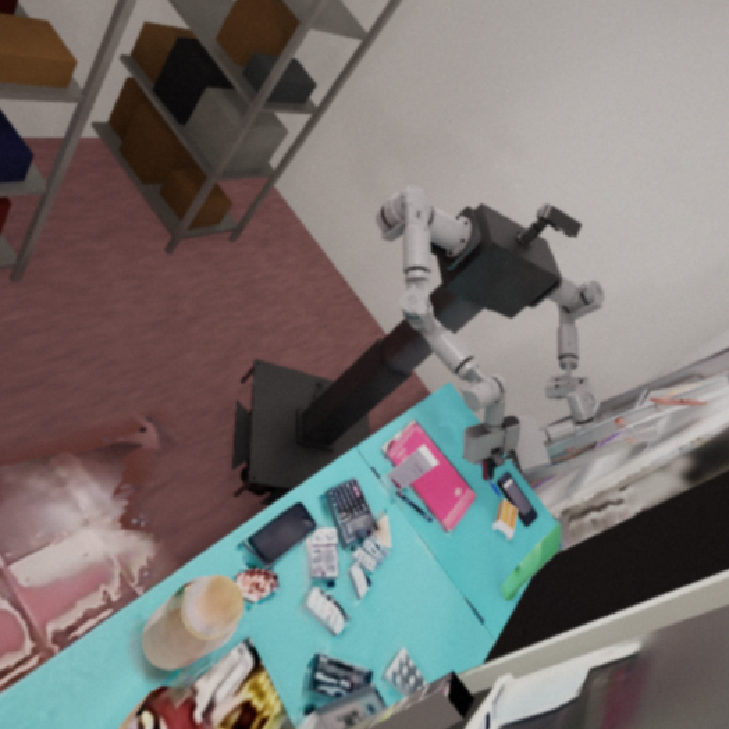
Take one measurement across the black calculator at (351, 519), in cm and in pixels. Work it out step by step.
True size ≈ 14.3 cm
Edges: (337, 484), (360, 539)
Size in pixels = √((360 − 337)² + (539 − 484)²) = 60 px
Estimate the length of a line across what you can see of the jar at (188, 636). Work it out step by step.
True size ≈ 10.8 cm
Edges: (165, 601), (201, 656)
Size in pixels = √((201 − 165)² + (656 − 601)²) = 66 px
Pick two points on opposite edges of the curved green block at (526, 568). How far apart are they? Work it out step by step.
True size ≈ 23.7 cm
Edges: (502, 594), (560, 534)
Size in pixels = √((560 − 502)² + (594 − 534)²) = 83 px
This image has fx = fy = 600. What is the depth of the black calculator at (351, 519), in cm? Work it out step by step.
Distance = focal length × true size ÷ size in pixels = 600 × 14.3 ÷ 60 = 143.0 cm
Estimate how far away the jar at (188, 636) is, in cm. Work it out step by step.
Distance = focal length × true size ÷ size in pixels = 600 × 10.8 ÷ 66 = 98.2 cm
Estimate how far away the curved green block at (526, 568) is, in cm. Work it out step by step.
Distance = focal length × true size ÷ size in pixels = 600 × 23.7 ÷ 83 = 171.3 cm
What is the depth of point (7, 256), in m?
2.317
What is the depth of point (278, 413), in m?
2.498
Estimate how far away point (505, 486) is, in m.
1.899
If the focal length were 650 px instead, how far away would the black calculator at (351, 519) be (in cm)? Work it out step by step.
Distance = focal length × true size ÷ size in pixels = 650 × 14.3 ÷ 60 = 154.9 cm
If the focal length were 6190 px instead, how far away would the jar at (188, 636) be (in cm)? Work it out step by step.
Distance = focal length × true size ÷ size in pixels = 6190 × 10.8 ÷ 66 = 1012.9 cm
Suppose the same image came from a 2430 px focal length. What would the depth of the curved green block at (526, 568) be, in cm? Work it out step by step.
Distance = focal length × true size ÷ size in pixels = 2430 × 23.7 ÷ 83 = 693.9 cm
